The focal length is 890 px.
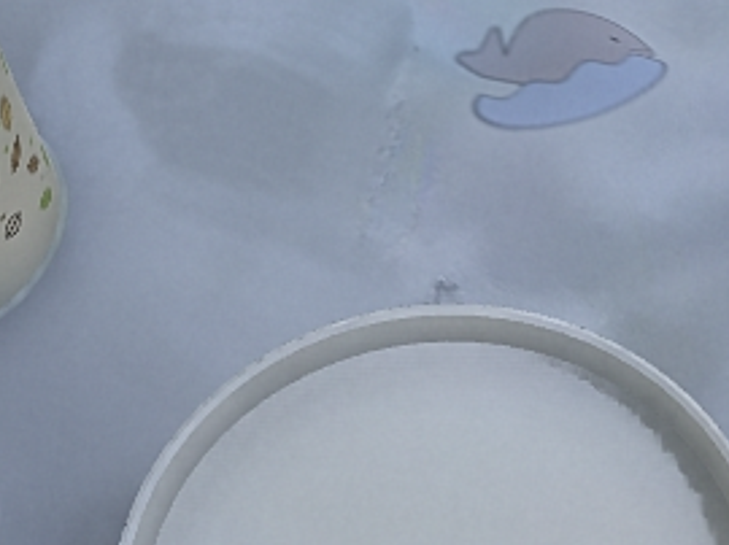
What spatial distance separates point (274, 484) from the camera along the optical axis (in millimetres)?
73

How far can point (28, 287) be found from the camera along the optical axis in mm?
183

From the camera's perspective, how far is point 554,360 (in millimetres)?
77

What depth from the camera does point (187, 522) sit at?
7.2 centimetres

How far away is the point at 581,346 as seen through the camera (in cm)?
7.3

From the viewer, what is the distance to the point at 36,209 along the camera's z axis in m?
0.179

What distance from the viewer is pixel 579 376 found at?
0.248 ft

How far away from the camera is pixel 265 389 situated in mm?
77
